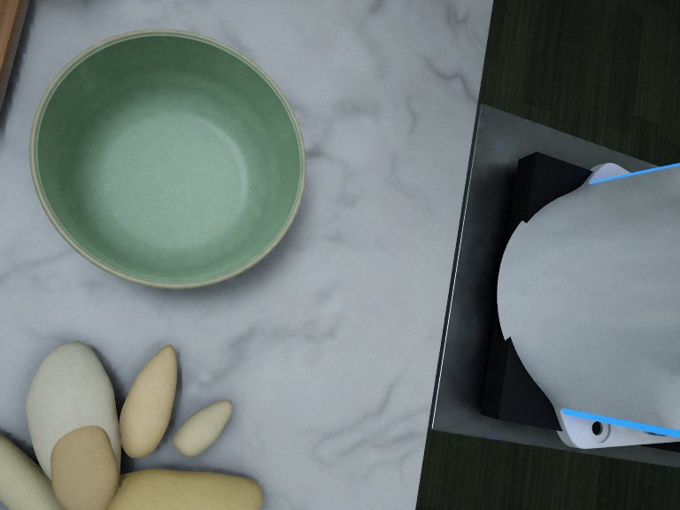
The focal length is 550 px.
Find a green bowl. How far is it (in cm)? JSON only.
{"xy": [162, 112], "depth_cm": 28.7}
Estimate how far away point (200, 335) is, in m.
0.289
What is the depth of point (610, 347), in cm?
28.0
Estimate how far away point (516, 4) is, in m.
1.510
